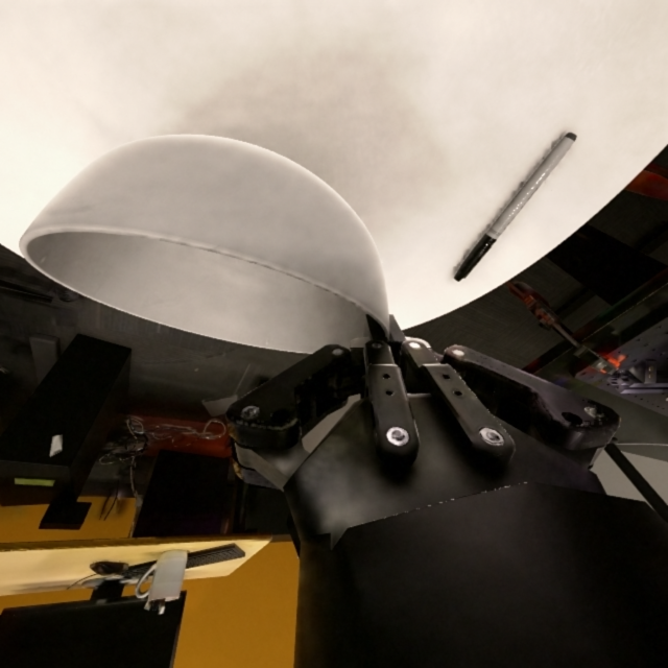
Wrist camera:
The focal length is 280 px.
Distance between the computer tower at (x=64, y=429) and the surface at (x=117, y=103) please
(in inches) 46.6 inches
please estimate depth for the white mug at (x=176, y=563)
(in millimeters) 922 millimeters
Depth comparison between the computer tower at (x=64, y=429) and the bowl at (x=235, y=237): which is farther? the computer tower
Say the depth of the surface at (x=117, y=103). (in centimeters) 17.6 centimeters
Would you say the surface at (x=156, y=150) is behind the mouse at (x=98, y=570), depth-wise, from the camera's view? no
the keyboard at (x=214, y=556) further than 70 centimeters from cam yes
